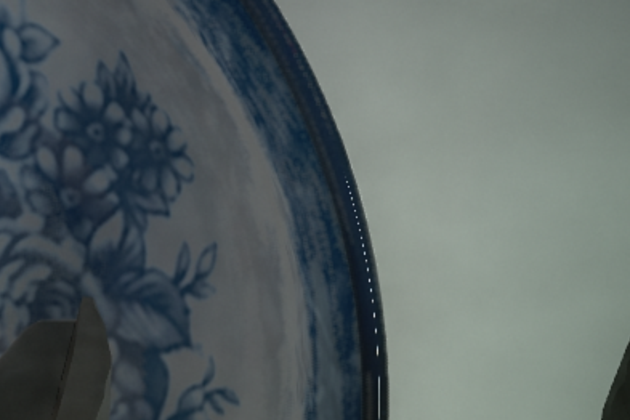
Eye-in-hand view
<question>left or right of the jaws: point (106, 199)
Return JSON.</question>
<answer>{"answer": "left"}</answer>
<question>Along the approach vector, what's the offset from the TCP to point (258, 252), in centimeters? Return JSON.</question>
<answer>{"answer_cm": 2.8}</answer>
<question>By how much, and which way, is point (258, 252) off to the side of the gripper, in centimeters? Return JSON. Use signs: + is right.</question>
<answer>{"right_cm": -0.4}</answer>
<question>How far to go forward till I'm level with point (106, 199), in centimeters? Return JSON.</question>
<answer>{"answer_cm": 4.7}</answer>
